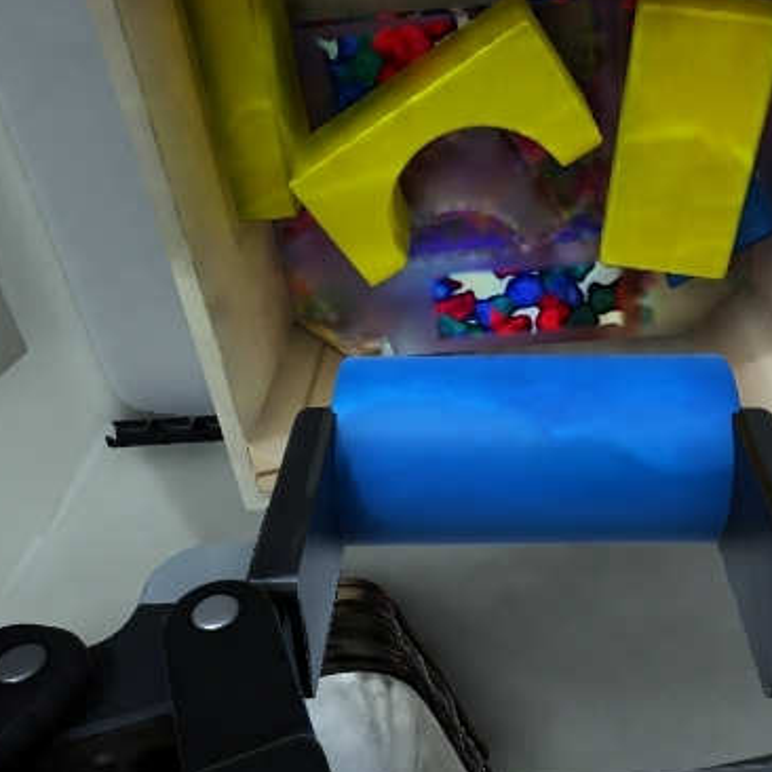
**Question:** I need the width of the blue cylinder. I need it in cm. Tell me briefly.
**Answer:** Roughly 2.9 cm.

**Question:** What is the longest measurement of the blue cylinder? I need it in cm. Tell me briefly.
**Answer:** 5.7 cm or so.

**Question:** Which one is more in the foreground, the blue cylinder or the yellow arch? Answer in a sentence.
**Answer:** It looks like the blue cylinder is nearer.

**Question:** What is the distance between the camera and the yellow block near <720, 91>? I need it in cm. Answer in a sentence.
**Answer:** I'd estimate 18.4 cm.

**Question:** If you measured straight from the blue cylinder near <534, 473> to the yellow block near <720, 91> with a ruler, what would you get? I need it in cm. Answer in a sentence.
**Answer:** I get 9.8 cm.

